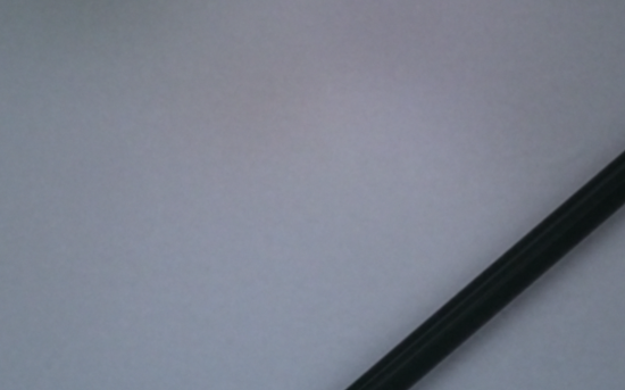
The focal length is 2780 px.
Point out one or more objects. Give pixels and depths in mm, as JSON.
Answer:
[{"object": "makeup brush", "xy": [524, 263], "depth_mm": 481}]

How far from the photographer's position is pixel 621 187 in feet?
1.611

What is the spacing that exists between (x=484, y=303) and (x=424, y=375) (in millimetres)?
17

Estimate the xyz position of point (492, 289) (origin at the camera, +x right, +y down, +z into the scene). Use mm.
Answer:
(31, 16, 478)

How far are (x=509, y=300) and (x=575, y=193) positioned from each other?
0.081 ft

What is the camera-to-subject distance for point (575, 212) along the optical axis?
487mm

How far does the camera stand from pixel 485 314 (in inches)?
18.79

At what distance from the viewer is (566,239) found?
485 millimetres

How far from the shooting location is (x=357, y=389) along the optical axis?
467mm

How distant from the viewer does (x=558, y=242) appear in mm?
485

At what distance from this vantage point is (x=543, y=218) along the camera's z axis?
1.605 feet

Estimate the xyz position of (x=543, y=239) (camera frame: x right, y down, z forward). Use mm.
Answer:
(40, 8, 484)

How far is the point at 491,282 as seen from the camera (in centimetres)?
47.9

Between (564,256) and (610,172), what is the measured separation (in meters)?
0.018

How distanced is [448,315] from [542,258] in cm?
2.1
